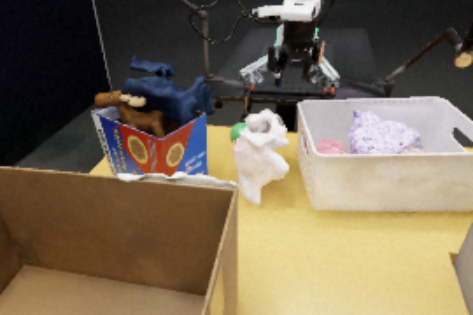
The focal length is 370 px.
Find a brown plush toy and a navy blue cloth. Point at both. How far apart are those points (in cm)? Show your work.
Brown plush toy: at (116, 97), depth ≈ 88.2 cm
Navy blue cloth: at (179, 98), depth ≈ 84.6 cm
Gap across the image ≈ 15.2 cm
Depth gap = 88.2 − 84.6 = 3.6 cm
Total distance = √(gap across the image² + depth gap²) = √(15.2² + 3.6²) = 15.6 cm
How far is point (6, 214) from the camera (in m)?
0.718
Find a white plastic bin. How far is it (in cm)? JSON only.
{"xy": [370, 177], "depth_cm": 81.3}
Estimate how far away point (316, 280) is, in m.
0.718
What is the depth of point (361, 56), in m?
1.561
